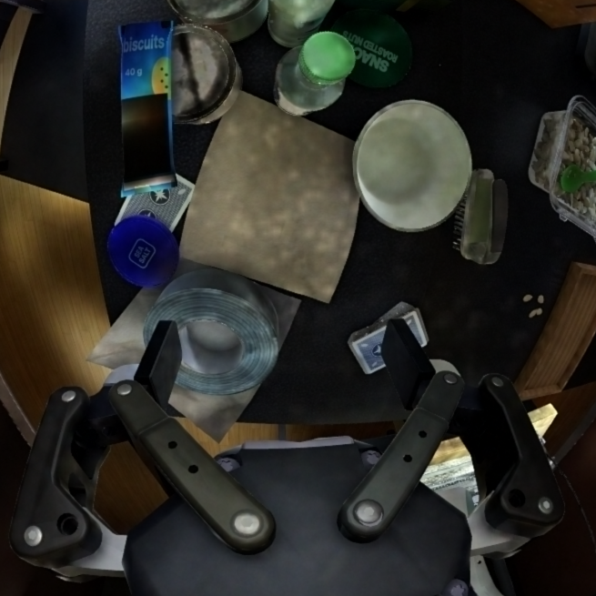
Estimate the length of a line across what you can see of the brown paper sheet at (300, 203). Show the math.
Actual size: about 16.8 cm
Endpoints: (200, 170), (356, 222)
Size in the image = sqrt((356 - 200)^2 + (222 - 170)^2) = 164 px
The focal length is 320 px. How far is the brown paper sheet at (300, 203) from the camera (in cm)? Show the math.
Distance from the camera = focal length * actual size / size in the image = 320 * 16.8 / 164 = 32.8 cm
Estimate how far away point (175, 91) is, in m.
0.22
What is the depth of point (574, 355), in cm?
41.1
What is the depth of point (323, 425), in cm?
155.1
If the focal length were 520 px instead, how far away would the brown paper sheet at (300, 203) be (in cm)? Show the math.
Distance from the camera = focal length * actual size / size in the image = 520 * 16.8 / 164 = 53.3 cm
